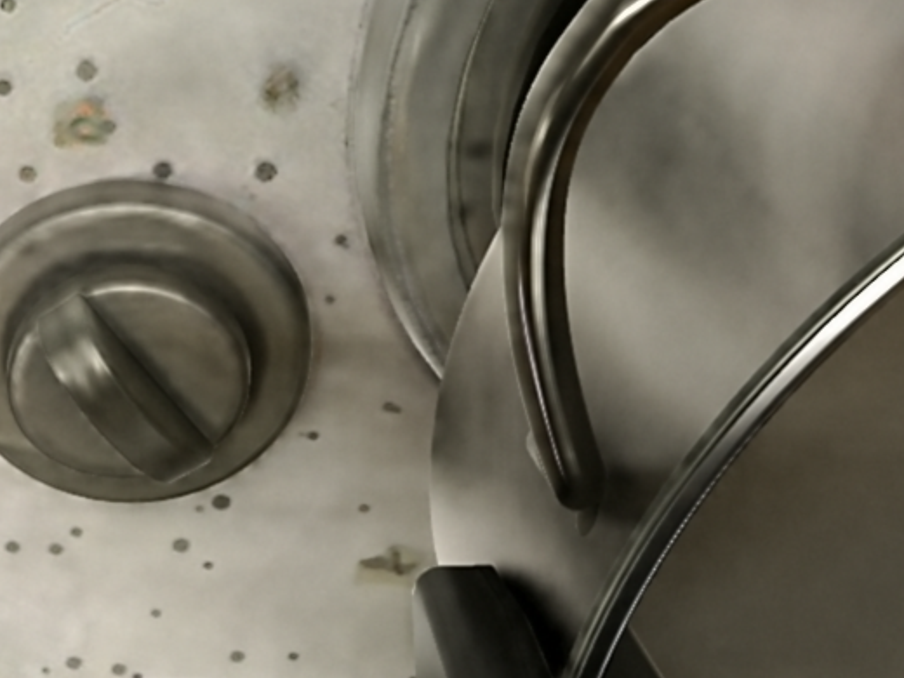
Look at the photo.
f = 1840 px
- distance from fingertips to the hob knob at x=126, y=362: 100mm
